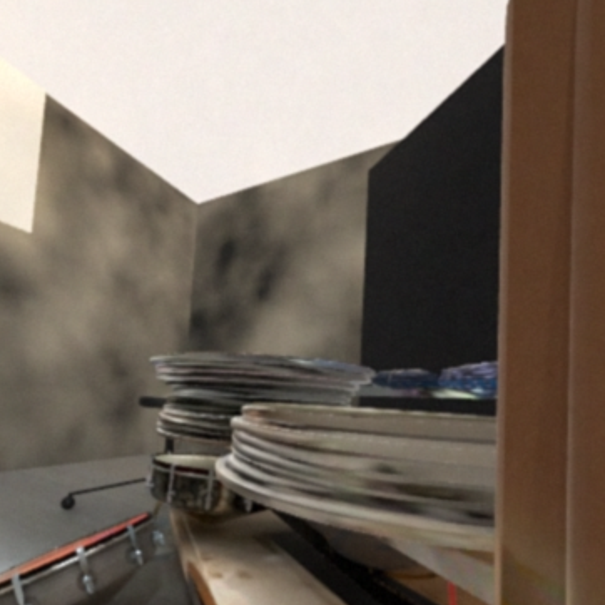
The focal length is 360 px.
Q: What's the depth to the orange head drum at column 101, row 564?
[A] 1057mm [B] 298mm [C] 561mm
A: C
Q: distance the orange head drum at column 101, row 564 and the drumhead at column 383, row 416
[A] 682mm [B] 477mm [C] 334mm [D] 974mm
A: A
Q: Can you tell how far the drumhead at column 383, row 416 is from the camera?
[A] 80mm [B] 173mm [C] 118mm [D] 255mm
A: D
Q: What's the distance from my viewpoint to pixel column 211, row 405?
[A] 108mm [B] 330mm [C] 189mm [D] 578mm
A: D
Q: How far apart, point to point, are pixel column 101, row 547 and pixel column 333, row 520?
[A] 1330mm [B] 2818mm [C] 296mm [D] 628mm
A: D
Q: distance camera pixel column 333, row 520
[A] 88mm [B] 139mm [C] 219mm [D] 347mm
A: C
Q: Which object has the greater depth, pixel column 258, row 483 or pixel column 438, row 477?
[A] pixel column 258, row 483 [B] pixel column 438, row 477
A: A
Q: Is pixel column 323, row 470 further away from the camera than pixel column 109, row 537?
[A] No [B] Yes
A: A
